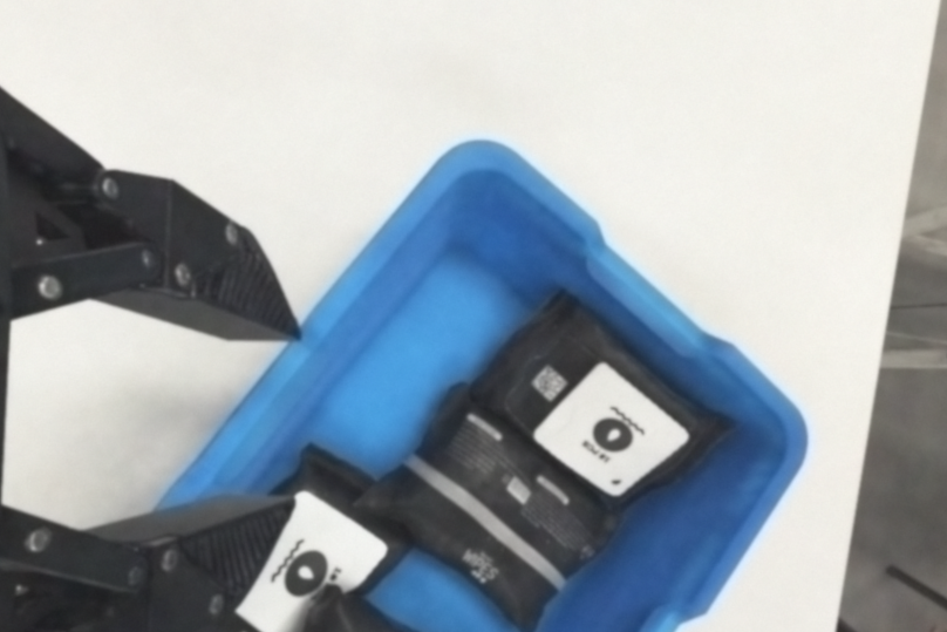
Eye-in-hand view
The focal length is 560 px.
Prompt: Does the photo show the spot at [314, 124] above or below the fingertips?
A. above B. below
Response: A.

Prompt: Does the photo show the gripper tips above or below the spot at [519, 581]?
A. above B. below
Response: A.

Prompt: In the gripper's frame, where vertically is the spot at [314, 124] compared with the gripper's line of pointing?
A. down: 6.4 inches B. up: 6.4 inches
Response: B.

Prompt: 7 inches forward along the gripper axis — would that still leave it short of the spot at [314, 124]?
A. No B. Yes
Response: A.

